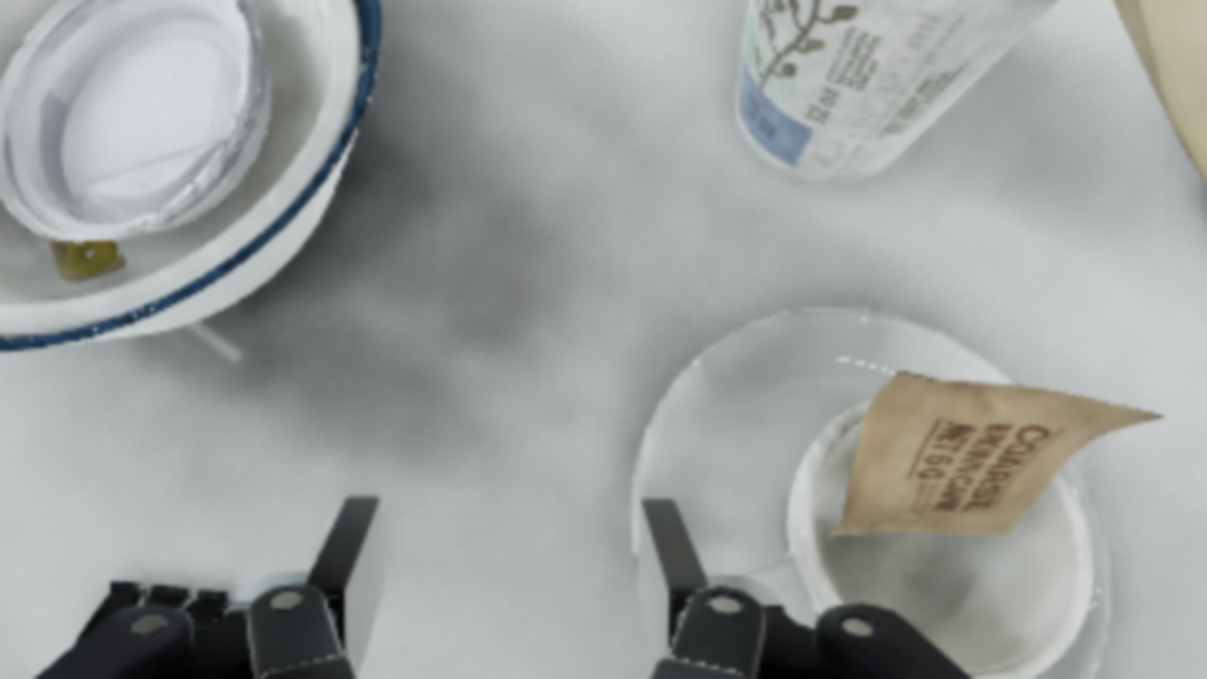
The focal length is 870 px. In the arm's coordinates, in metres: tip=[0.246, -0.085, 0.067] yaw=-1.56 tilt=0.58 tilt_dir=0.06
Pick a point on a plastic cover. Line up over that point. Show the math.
Plastic cover: at (235, 165)
Spot straight below the gripper: (520, 561)
Offset right in the image ≈ -0.085 m
Offset up in the image ≈ 0.111 m
Image right, in the arm's axes = (cos(yaw), sin(yaw)) = (cos(-1.56), sin(-1.56)) = (0.011, -1.000)
Image up, in the arm's axes = (-sin(yaw), cos(yaw)) = (1.000, 0.011)
Move = offset right × image right + offset up × image up = -0.085 × (0.011, -1.000) + 0.111 × (1.000, 0.011) = (0.110, 0.086) m
New position = tip + move = (0.246, -0.085) + (0.110, 0.086) = (0.356, 0.001) m
Length of the move = √(0.110² + 0.086²) = 0.140 m
Lined up before moving (within 0.02 m)? 0.140 ≥ 0.02, so no
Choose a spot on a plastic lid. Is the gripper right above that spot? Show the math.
Plastic lid: at (118, 68)
Spot straight below the gripper: (520, 561)
Offset right in the image ≈ -0.133 m
Offset up in the image ≈ 0.153 m
Image right, in the arm's axes = (cos(yaw), sin(yaw)) = (cos(-1.56), sin(-1.56)) = (0.011, -1.000)
Image up, in the arm's axes = (-sin(yaw), cos(yaw)) = (1.000, 0.011)
Move = offset right × image right + offset up × image up = -0.133 × (0.011, -1.000) + 0.153 × (1.000, 0.011) = (0.152, 0.135) m
New position = tip + move = (0.246, -0.085) + (0.152, 0.135) = (0.398, 0.050) m
Length of the move = √(0.152² + 0.135²) = 0.203 m
Lined up (within 0.02 m)? 0.203 ≥ 0.02, so no
